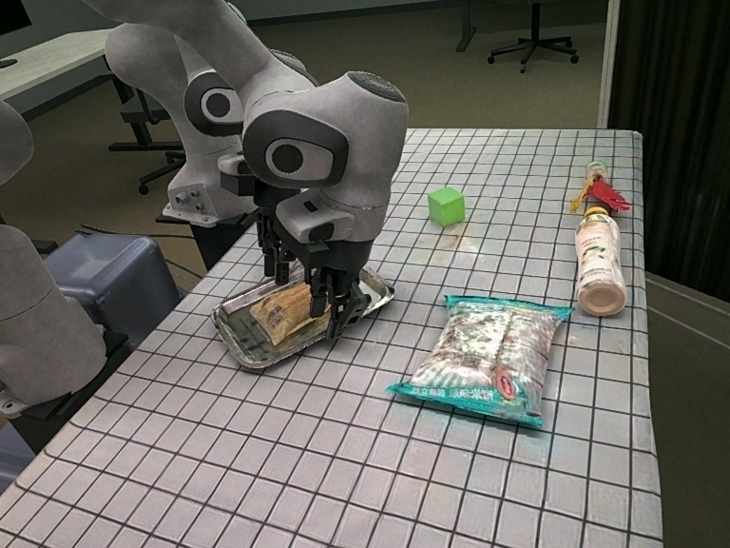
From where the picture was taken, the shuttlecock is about 101.6 centimeters away.
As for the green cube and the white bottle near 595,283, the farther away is the green cube.
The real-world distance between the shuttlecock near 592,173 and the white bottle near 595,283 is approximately 37.2 centimeters.
